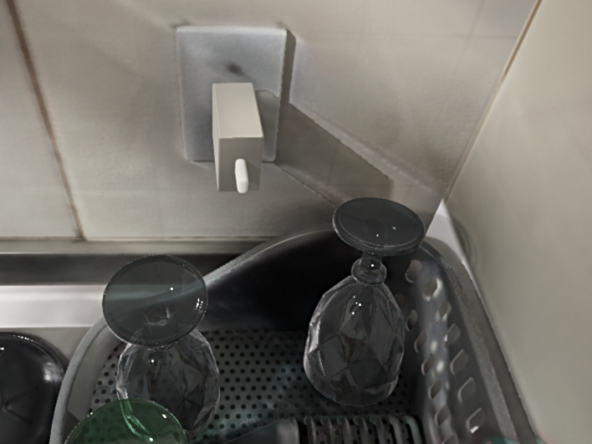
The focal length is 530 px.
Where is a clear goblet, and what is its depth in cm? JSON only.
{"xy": [375, 332], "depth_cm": 39.7}
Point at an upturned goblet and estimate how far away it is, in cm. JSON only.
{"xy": [166, 355], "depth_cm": 36.6}
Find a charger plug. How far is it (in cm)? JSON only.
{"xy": [245, 166], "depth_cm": 31.6}
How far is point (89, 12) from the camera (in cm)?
32.2
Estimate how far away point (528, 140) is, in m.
0.340
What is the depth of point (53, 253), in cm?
47.5
